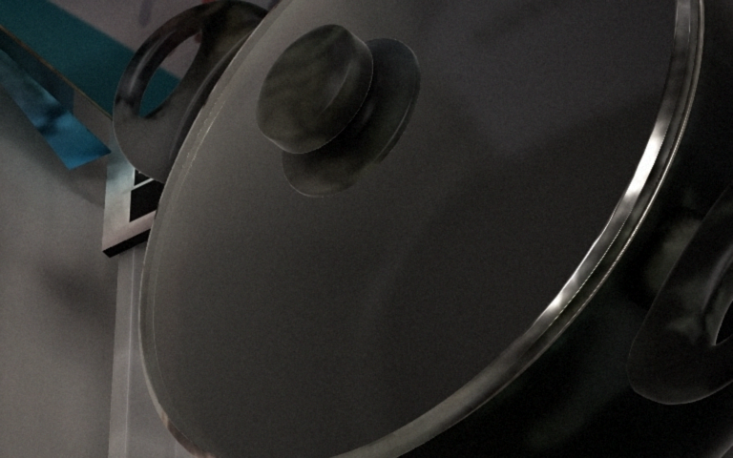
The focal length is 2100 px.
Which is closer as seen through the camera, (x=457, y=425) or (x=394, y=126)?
(x=457, y=425)

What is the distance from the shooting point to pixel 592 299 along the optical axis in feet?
2.026

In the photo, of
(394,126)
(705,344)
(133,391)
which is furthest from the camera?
(133,391)

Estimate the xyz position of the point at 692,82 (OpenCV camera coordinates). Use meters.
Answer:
(0.098, -0.044, 0.633)

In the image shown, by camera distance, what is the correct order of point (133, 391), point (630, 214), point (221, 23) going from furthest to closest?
point (133, 391) → point (221, 23) → point (630, 214)

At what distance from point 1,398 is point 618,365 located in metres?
0.335

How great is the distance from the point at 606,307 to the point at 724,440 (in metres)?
0.082

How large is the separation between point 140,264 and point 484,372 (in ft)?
1.186

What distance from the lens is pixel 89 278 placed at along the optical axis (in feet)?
3.182

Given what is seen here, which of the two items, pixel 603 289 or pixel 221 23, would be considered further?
pixel 221 23

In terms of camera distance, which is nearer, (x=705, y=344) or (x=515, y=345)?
(x=705, y=344)

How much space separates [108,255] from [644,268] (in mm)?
397

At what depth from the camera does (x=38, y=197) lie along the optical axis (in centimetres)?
96.9

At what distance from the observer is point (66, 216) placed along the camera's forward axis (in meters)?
0.979

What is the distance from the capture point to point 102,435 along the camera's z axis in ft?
3.021

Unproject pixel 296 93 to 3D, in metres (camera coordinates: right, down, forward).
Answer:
(-0.023, -0.044, 0.679)

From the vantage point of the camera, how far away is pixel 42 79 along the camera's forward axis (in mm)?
979

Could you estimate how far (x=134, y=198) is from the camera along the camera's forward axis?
3.173 feet

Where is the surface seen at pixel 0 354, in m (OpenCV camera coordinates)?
(-0.155, 0.053, 0.891)

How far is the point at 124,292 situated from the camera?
943mm

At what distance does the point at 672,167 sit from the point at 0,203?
16.09 inches

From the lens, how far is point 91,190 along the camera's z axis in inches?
39.63

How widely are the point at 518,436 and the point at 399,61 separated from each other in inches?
5.31
